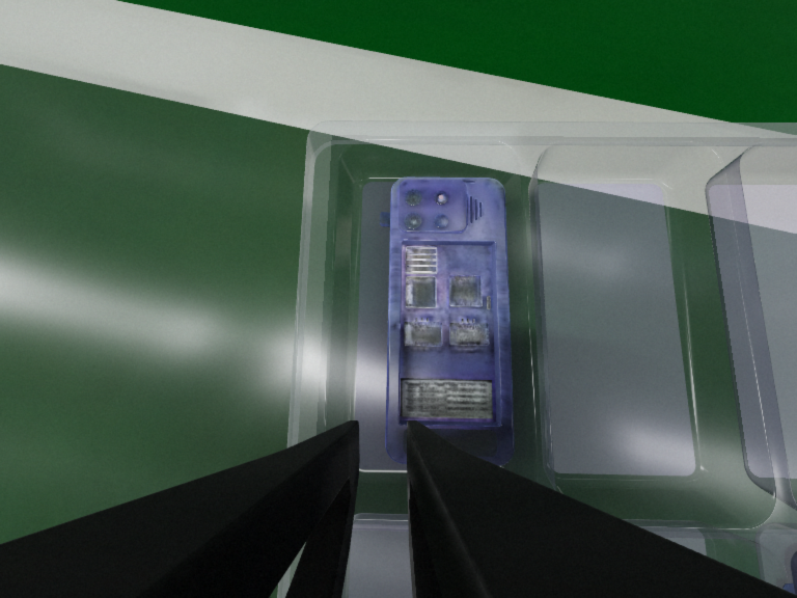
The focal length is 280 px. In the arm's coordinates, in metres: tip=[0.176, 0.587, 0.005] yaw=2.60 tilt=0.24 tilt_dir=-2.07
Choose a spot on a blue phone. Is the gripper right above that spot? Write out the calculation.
Blue phone: at (454, 282)
Where the gripper would land: (389, 405)
Offset right in the picture ≈ 0.029 m
Offset up in the picture ≈ 0.054 m
Picture right, in the arm's axes = (cos(yaw), sin(yaw)) = (cos(2.60), sin(2.60)) = (-0.857, 0.516)
Picture up, in the arm's axes = (-sin(yaw), cos(yaw)) = (-0.516, -0.857)
Move = offset right × picture right + offset up × picture up = 0.029 × (-0.857, 0.516) + 0.054 × (-0.516, -0.857) = (-0.053, -0.031) m
Target = tip + move = (0.176, 0.587) + (-0.053, -0.031) = (0.123, 0.556) m
Length of the move = √((-0.053)² + (-0.031)²) = 0.061 m
Lined up (within 0.02 m)? 0.061 ≥ 0.02, so no
